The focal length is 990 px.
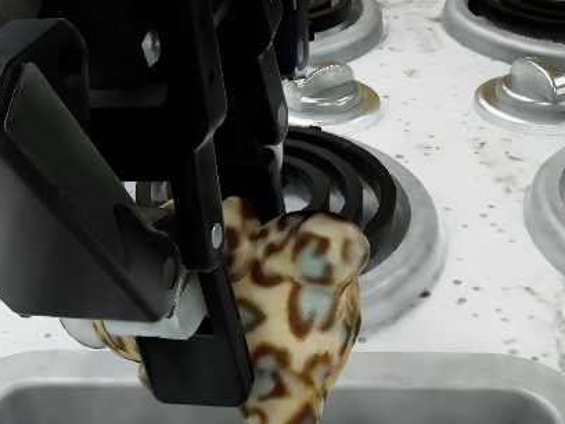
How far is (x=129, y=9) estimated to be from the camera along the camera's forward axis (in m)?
0.150

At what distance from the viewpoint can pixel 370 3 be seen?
52.7cm

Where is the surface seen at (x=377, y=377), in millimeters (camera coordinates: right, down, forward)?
(27, 48, 290)

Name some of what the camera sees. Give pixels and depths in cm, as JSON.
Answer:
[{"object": "stove knob", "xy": [532, 85], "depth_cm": 43.7}]

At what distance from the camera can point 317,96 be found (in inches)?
16.95

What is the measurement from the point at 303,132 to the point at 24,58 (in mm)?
272

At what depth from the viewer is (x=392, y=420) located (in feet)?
0.958

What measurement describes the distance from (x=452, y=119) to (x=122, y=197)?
312mm

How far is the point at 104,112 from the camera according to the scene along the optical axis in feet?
0.538

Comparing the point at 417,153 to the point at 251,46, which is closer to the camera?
the point at 251,46

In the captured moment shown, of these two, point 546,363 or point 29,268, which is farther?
point 546,363

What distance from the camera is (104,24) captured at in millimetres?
145

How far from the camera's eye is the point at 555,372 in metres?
0.293

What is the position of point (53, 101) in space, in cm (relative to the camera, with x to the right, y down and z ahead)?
(-2.9, -1.4, 12.3)

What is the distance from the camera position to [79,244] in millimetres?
134

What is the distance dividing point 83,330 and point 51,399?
0.074 m

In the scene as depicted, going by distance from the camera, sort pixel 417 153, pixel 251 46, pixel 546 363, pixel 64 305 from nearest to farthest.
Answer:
pixel 64 305 → pixel 251 46 → pixel 546 363 → pixel 417 153

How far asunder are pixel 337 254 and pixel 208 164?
1.54 inches
